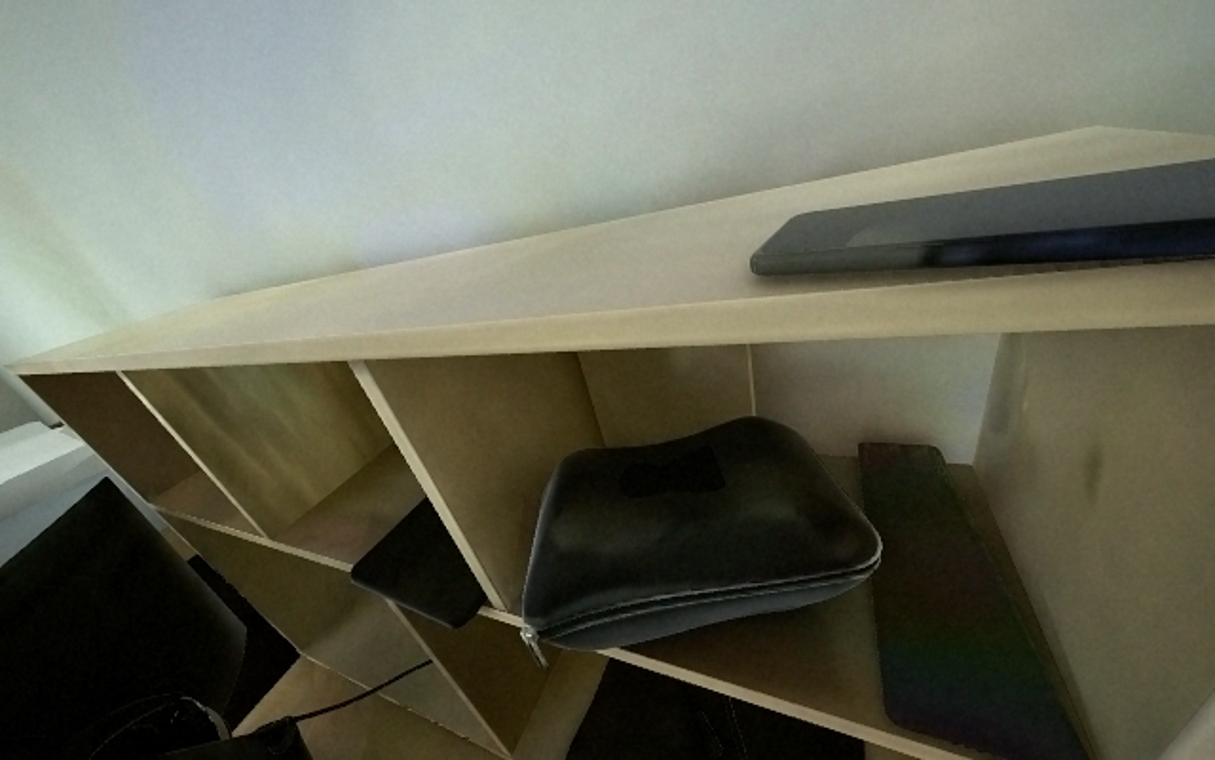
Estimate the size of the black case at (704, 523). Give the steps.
Actual size ≈ 21.9 cm
Opposite edges: (527, 568), (844, 489)
Size in the image = √((844 - 527)² + (568 - 489)²) = 327 px
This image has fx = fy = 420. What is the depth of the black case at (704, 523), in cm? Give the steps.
Distance = focal length × actual size / size in the image = 420 × 21.9 / 327 = 28.1 cm
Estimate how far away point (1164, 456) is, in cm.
17.5
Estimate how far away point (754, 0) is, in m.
0.311
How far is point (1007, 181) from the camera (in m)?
0.195
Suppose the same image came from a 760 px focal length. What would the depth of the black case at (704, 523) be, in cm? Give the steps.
Distance = focal length × actual size / size in the image = 760 × 21.9 / 327 = 50.9 cm
